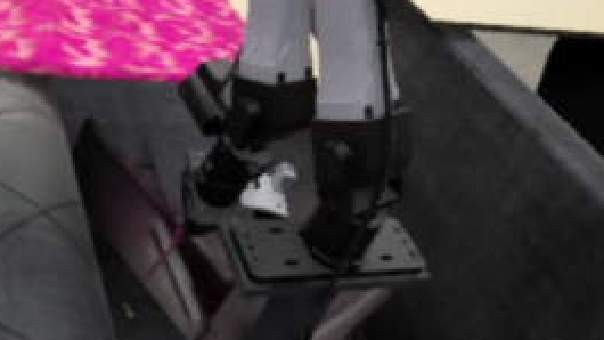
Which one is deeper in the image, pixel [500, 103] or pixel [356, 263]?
Pixel [500, 103].
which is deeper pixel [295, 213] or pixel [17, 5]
Pixel [295, 213].
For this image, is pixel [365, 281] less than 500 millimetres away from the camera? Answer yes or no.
No.
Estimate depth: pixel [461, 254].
Approx. 1232 millimetres.
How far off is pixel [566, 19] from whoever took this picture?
Approx. 1491 millimetres.
